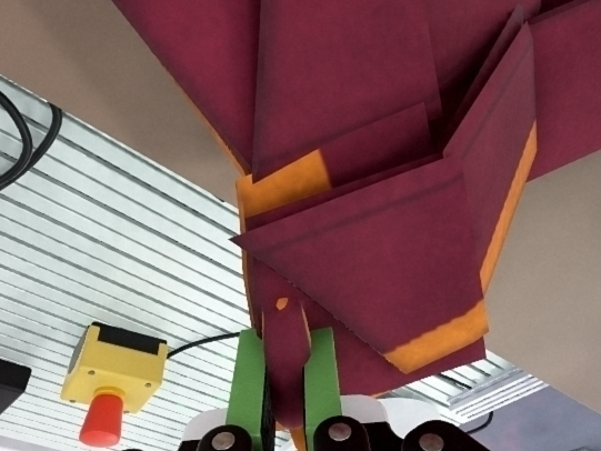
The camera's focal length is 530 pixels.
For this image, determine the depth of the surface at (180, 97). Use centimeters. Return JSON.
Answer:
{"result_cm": 22.4}
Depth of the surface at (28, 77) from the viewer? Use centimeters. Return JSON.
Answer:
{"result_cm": 21.5}
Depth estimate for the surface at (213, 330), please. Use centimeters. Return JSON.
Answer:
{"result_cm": 55.4}
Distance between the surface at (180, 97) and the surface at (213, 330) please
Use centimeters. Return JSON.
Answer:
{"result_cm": 37.0}
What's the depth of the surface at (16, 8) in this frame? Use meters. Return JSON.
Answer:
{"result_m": 0.195}
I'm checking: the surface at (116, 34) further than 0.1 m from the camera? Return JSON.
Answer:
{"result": true}
